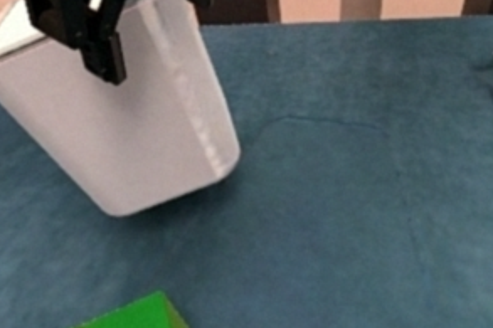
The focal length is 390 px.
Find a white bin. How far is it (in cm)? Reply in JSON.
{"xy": [160, 162], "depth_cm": 29.8}
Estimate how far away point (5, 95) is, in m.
0.244
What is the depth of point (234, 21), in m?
0.751
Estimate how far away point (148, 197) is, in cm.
31.9
